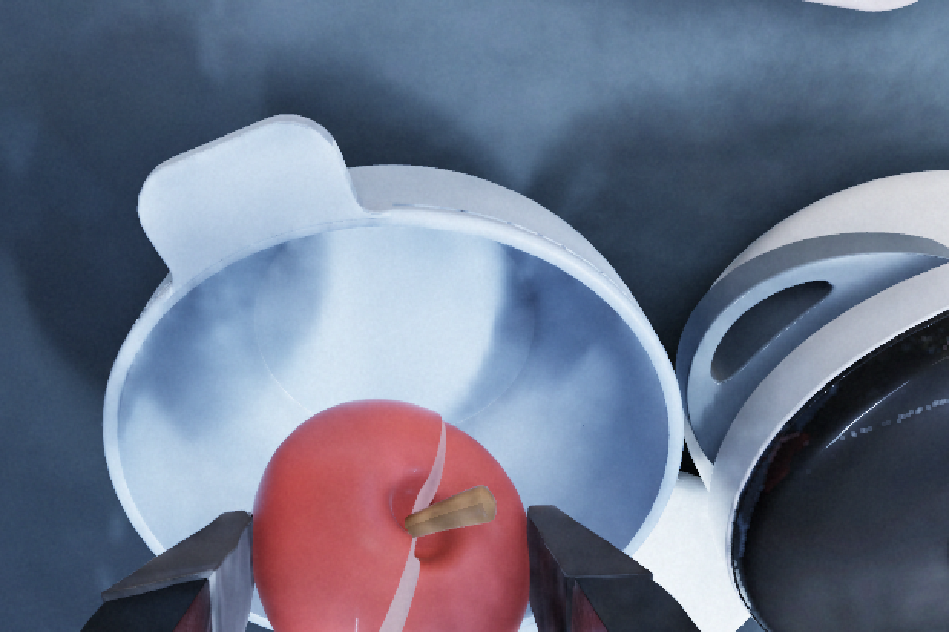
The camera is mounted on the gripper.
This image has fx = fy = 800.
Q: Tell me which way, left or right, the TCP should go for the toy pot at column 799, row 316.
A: Looks like right.
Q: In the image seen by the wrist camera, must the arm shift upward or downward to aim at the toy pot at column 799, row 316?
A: Up from the camera's view.
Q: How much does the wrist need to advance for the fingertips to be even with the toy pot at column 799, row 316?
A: Around 1.5cm forward.
